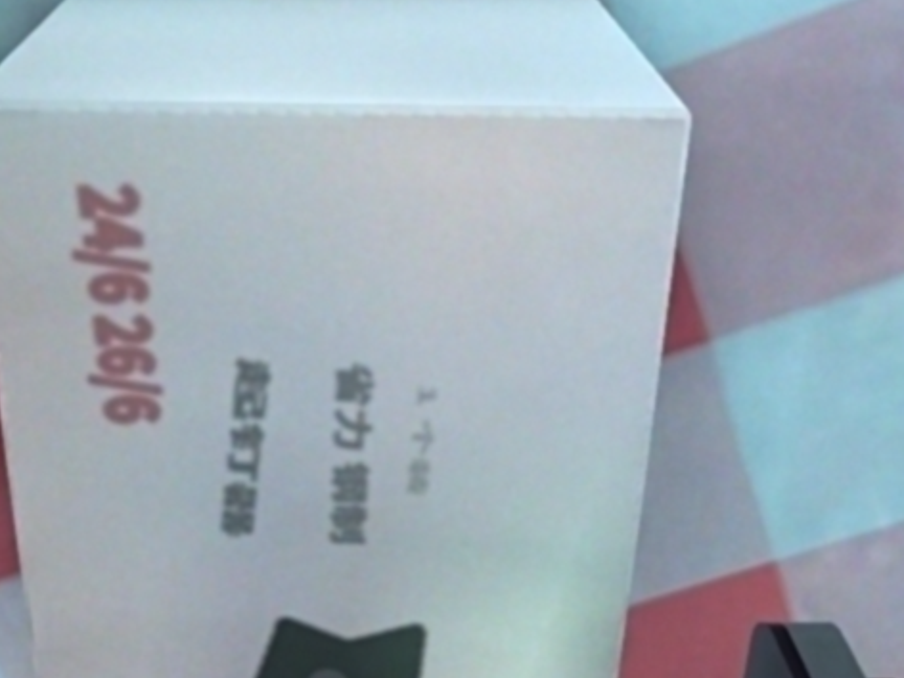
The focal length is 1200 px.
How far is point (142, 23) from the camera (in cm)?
12.8
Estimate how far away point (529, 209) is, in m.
0.105
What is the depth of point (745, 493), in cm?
17.5
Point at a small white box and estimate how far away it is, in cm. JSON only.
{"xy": [364, 634], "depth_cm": 12.5}
